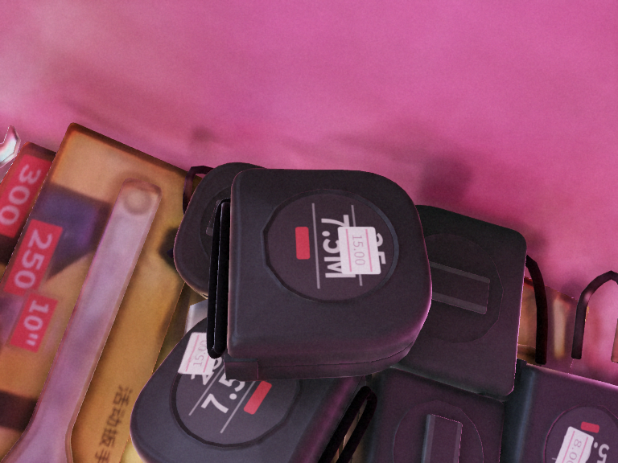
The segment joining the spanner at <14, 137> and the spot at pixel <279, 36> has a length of 7.5 inches.
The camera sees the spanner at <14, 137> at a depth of 12.8 inches.
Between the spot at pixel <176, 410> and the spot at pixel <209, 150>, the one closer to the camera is the spot at pixel <176, 410>.
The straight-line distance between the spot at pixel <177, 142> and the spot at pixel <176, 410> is 5.2 inches.
